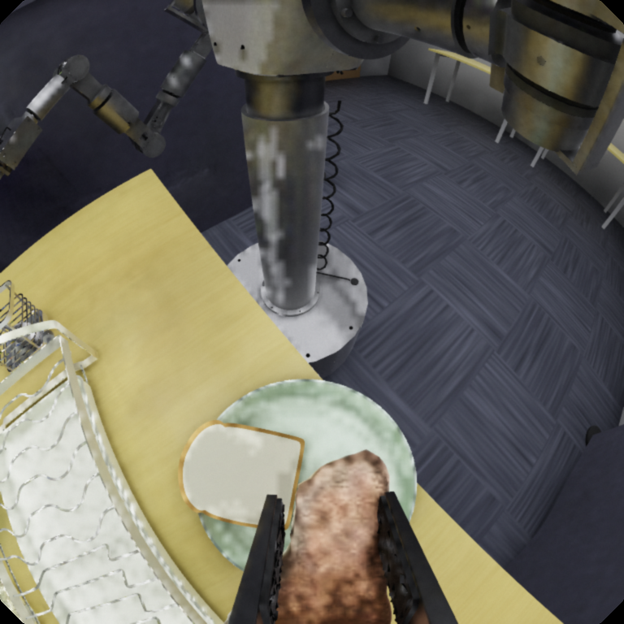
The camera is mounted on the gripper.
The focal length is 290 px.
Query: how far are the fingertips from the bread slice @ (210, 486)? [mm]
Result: 175mm.
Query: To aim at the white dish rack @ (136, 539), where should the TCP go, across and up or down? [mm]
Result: Left by 151mm, down by 107mm.
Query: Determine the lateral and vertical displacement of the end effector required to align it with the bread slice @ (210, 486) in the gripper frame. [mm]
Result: Left by 100mm, down by 85mm.
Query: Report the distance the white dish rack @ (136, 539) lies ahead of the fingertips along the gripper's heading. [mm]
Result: 49mm.
